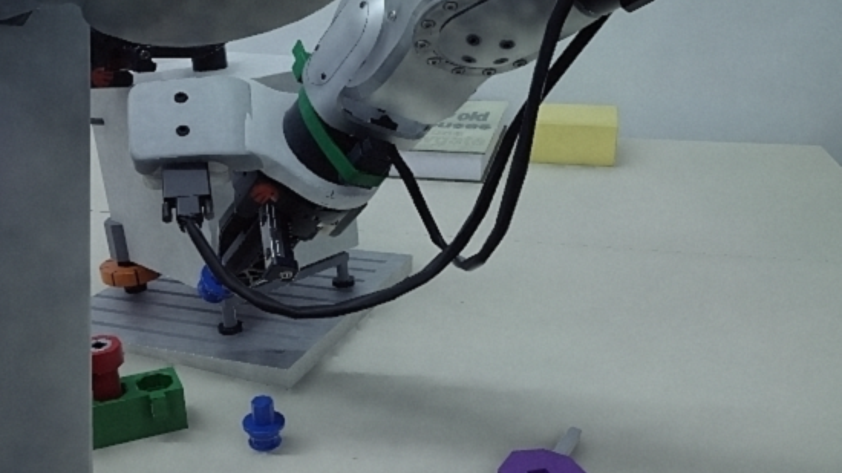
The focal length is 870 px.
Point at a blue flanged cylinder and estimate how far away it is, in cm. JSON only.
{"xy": [262, 426], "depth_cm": 46.0}
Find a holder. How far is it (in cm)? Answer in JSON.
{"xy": [132, 417], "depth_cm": 47.2}
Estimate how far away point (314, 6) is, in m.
0.204
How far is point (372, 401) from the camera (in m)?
0.511
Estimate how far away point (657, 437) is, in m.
0.472
